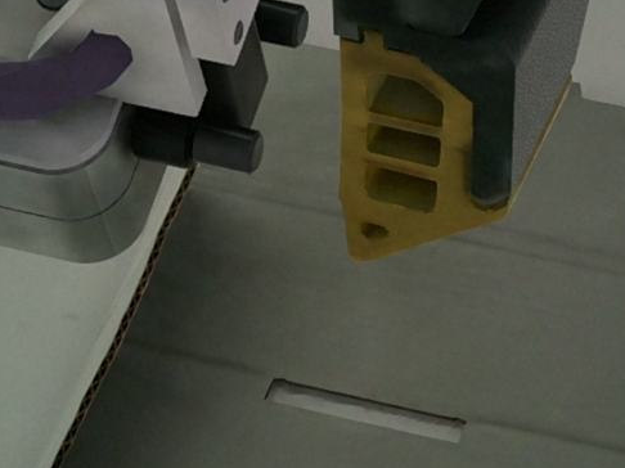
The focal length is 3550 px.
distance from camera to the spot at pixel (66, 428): 22.4 inches
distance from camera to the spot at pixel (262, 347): 24.4 inches
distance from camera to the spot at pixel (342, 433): 23.8 inches
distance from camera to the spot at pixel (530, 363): 24.2 inches
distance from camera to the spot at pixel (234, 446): 23.8 inches
